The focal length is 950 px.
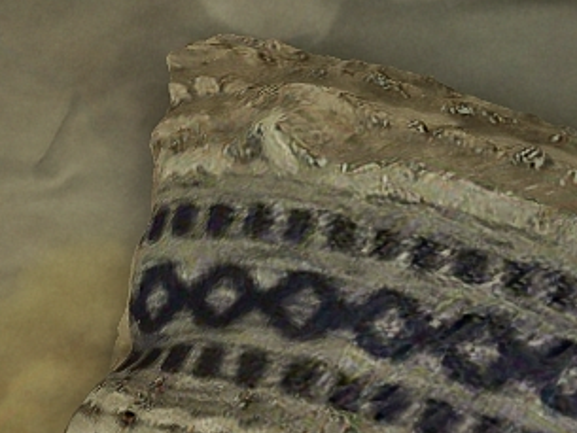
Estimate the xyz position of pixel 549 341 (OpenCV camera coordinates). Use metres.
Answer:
(0.120, 0.058, 0.448)

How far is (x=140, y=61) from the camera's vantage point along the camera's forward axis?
60.0cm

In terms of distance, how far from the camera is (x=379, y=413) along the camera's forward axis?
1.381 ft

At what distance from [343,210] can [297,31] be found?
190 mm

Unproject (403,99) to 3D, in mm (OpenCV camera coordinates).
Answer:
(62, -64, 528)

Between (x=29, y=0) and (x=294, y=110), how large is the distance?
22.8 cm

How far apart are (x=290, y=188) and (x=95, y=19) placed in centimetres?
20.9

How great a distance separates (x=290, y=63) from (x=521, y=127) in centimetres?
13.1

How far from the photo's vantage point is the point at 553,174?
19.80 inches

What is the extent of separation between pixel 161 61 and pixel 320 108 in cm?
14.6

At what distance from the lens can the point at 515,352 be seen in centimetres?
44.2

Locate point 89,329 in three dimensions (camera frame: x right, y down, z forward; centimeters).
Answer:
(-11.7, 6.7, 54.7)

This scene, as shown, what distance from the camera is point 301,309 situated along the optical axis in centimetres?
45.0

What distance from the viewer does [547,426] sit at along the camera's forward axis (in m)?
0.426

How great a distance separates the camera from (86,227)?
0.562m

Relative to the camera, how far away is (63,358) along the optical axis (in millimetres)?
530

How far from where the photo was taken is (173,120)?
519 millimetres
